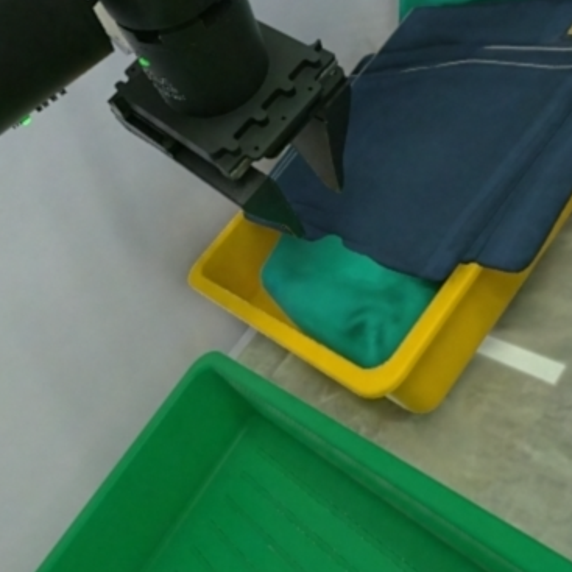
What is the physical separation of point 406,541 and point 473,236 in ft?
0.52

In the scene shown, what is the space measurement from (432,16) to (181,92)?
1.062ft

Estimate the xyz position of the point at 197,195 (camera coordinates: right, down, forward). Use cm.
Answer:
(-7.6, -7.9, 50.3)

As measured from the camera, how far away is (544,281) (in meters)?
0.35

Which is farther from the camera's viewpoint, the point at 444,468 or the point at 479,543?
the point at 444,468

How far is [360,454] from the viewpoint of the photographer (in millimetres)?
278

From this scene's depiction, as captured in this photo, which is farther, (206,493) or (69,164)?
(69,164)

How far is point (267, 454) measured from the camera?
1.310 ft

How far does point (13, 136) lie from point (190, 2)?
9.90 inches

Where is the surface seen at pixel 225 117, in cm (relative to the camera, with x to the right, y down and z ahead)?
(-2.9, -8.1, 27.6)

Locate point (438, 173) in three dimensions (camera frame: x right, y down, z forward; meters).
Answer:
(0.096, -0.071, 0.361)

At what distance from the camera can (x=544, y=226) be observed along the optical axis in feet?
0.95

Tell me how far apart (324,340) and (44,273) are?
23.4 cm

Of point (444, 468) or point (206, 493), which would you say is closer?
point (444, 468)

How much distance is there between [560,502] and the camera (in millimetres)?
273

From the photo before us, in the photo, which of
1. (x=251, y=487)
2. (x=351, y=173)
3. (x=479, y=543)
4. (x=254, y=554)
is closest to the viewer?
(x=479, y=543)

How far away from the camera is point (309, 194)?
0.44 m

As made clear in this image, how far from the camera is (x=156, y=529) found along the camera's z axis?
40.3 centimetres

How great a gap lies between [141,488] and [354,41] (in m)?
0.43

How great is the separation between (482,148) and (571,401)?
0.500 ft

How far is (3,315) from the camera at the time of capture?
44.4 cm

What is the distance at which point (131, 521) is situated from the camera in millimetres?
393

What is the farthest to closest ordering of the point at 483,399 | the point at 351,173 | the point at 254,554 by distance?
the point at 351,173
the point at 254,554
the point at 483,399
